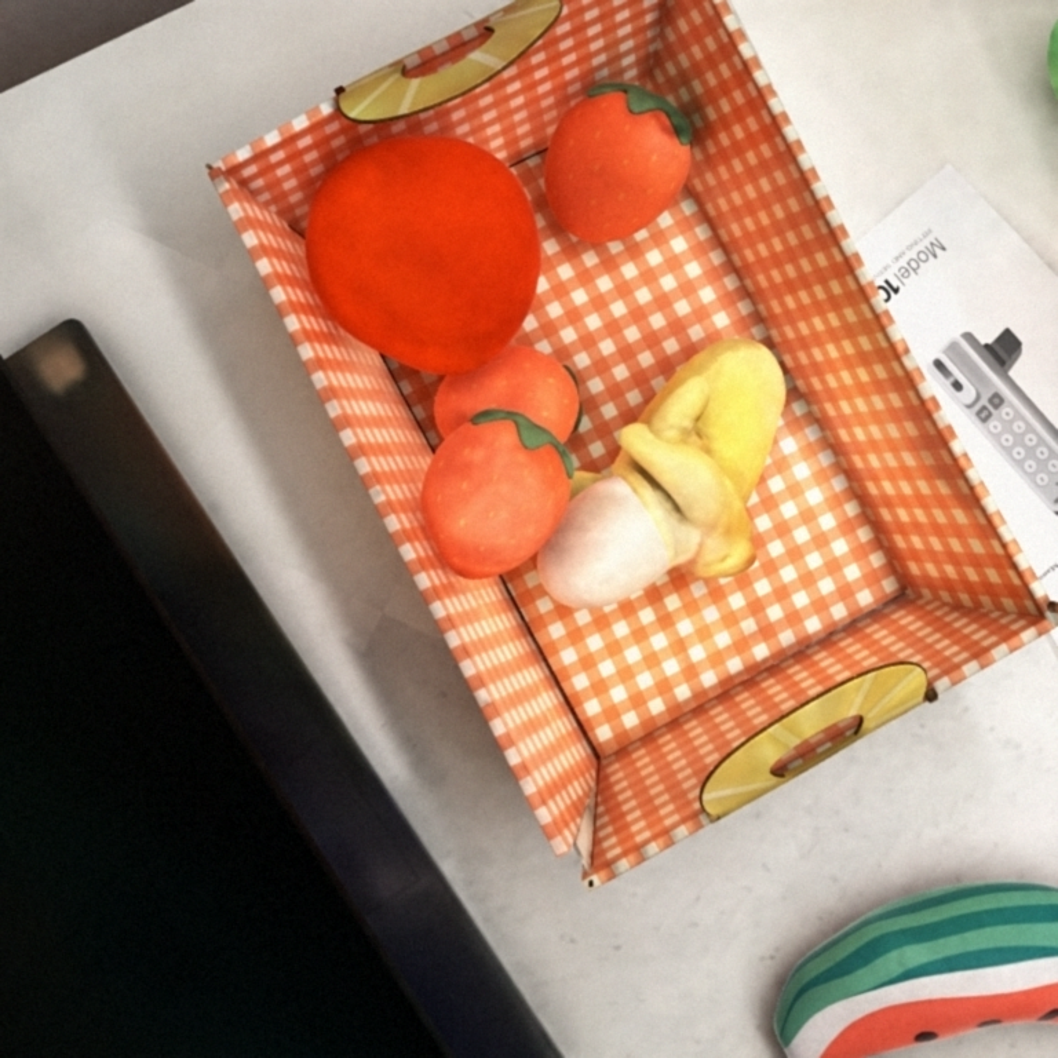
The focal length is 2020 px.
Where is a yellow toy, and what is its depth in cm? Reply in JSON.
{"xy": [609, 526], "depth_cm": 67.4}
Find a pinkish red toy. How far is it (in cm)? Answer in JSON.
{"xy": [499, 518], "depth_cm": 65.8}
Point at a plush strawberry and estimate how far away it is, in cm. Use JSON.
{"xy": [587, 192], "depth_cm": 70.7}
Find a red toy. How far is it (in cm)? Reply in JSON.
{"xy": [442, 225], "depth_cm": 67.0}
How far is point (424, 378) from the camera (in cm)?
75.1
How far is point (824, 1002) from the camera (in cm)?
70.3
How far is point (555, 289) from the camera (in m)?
0.753
